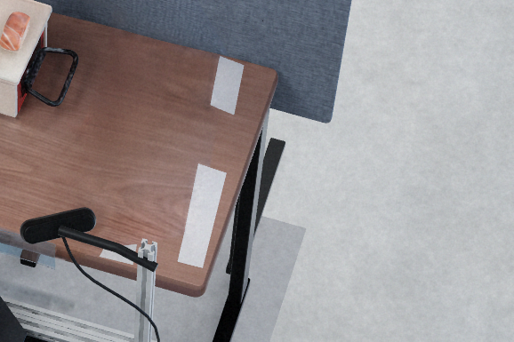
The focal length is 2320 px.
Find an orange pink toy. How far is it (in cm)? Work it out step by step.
Pixel: (15, 23)
Endpoints: (8, 50), (21, 12)
Size in pixels = √((21 − 8)² + (50 − 12)²) = 40 px
Real size ≈ 6.0 cm
Depth = focal length × real size / size in pixels = 2320 × 6.0 / 40 = 348.0 cm
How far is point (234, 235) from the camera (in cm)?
383.8
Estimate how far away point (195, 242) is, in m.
3.227
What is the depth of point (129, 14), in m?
3.411
